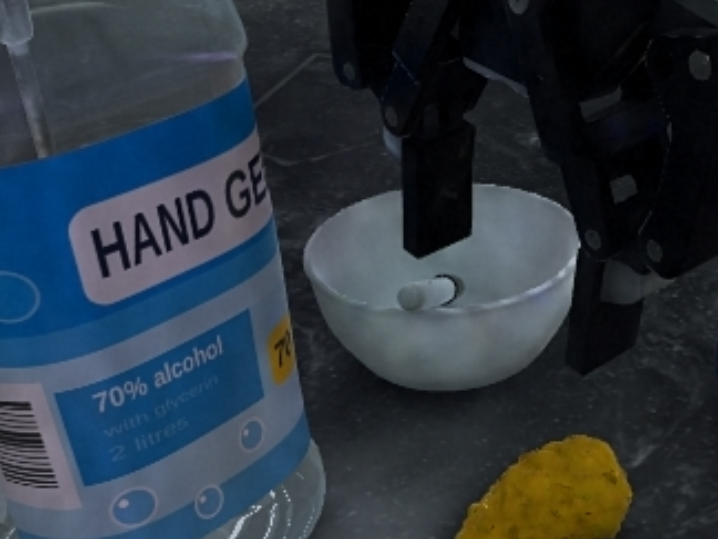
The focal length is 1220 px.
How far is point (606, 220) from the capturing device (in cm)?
28.1

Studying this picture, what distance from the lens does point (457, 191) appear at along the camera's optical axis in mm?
357

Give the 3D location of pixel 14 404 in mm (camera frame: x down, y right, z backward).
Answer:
(37, -91, -349)

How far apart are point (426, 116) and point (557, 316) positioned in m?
0.172

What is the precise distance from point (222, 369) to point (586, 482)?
121 millimetres

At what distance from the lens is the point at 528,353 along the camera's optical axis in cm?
48.8

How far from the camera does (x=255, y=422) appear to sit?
1.287 ft

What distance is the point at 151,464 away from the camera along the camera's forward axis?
0.368 m

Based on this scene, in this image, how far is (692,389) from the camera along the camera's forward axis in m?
0.482

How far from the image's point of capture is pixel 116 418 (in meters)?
0.357

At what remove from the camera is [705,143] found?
24.6 cm

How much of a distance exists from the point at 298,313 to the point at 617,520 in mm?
220

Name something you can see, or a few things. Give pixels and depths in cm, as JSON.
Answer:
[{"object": "clear bottle", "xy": [63, 29], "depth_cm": 31.4}, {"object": "toy drumstick", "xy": [581, 509], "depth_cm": 39.1}]

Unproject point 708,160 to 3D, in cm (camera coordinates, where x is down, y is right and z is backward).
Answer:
(-2.3, 7.3, -24.7)
